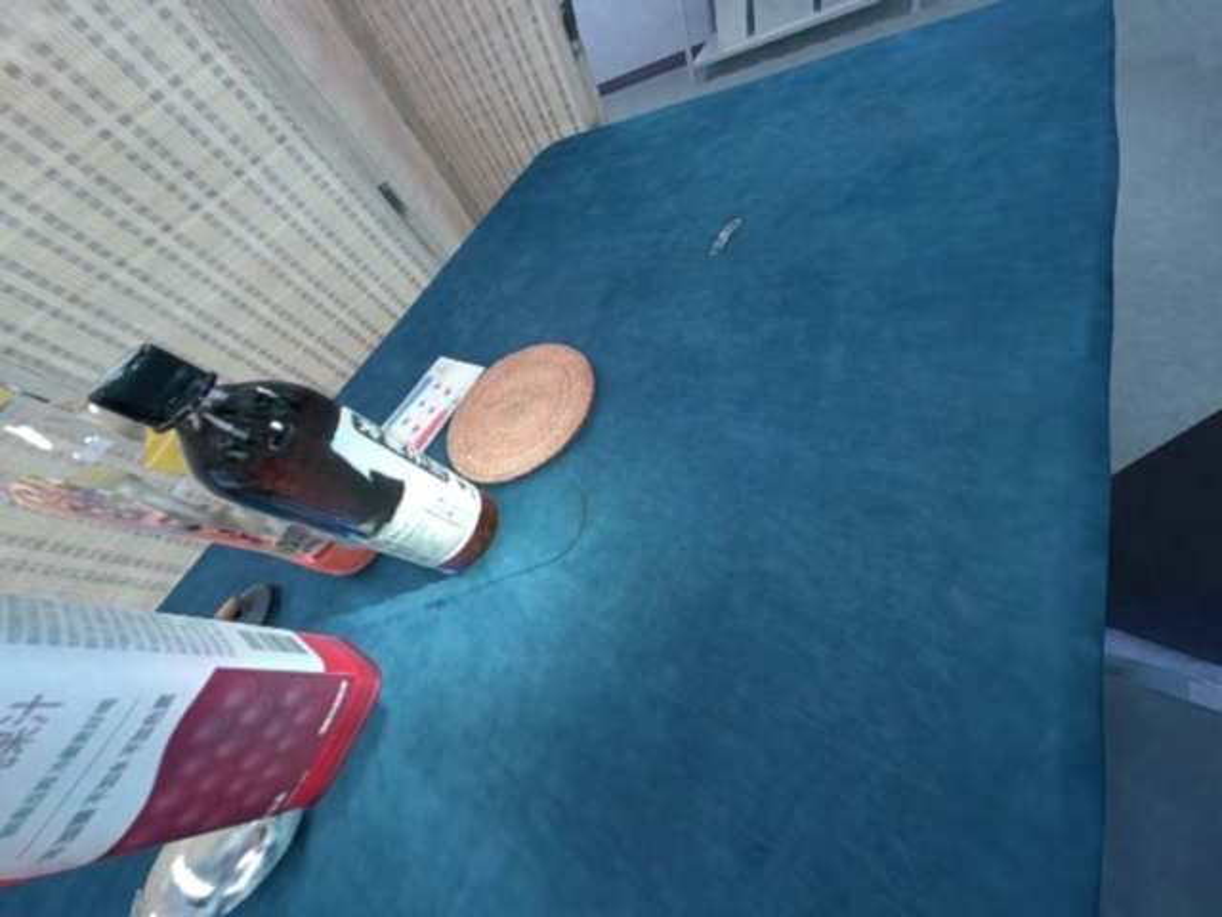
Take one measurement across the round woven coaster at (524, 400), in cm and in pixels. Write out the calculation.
Real size ≈ 15.4 cm
Edges: (460, 474), (581, 353)
Size in pixels = √((581 - 460)² + (474 - 353)²) = 171 px
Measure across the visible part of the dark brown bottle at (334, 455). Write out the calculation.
Real size ≈ 6.4 cm
Edges: (307, 527), (352, 411)
Size in pixels = √((352 - 307)² + (527 - 411)²) = 124 px
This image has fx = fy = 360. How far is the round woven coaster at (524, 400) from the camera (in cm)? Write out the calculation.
Depth = focal length · real size / size in pixels = 360 · 15.4 / 171 = 32.4 cm
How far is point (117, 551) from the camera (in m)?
0.496
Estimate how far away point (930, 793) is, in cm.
13.7
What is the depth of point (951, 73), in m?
0.340
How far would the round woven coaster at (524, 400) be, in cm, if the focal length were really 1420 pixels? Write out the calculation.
Depth = focal length · real size / size in pixels = 1420 · 15.4 / 171 = 127.9 cm
